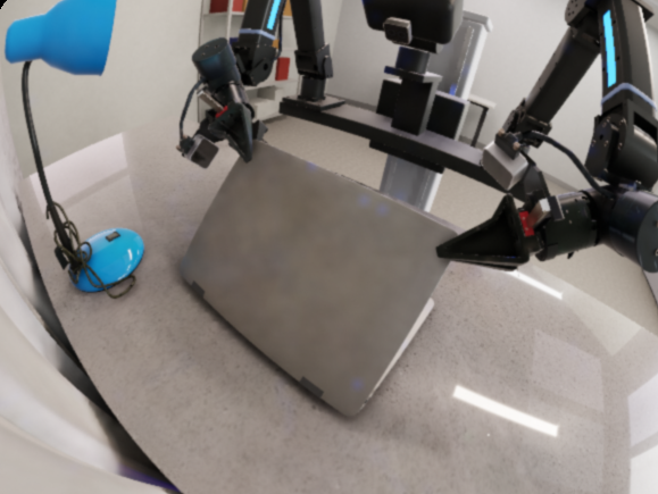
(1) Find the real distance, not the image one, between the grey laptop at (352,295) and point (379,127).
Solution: 47.7 centimeters.
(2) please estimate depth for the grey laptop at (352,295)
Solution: 29.3 centimeters.
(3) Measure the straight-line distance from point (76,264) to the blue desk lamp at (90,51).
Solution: 29.1 centimeters.
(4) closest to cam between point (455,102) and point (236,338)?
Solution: Point (236,338).
